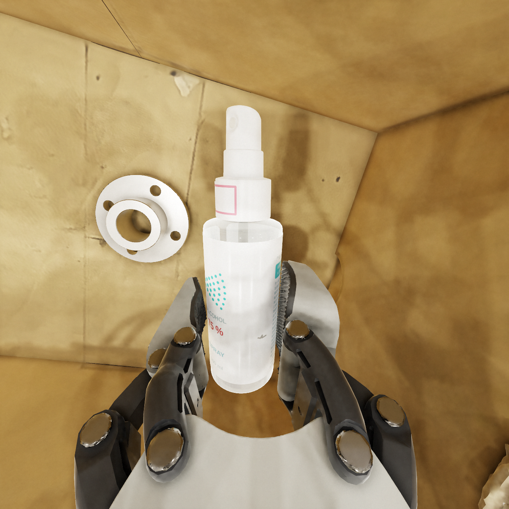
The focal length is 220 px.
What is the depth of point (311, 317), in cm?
8.4
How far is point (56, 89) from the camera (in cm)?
12.2
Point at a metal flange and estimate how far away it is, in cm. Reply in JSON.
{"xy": [139, 188], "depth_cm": 13.7}
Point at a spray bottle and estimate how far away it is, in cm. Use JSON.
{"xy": [247, 368], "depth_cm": 11.7}
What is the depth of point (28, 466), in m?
0.118
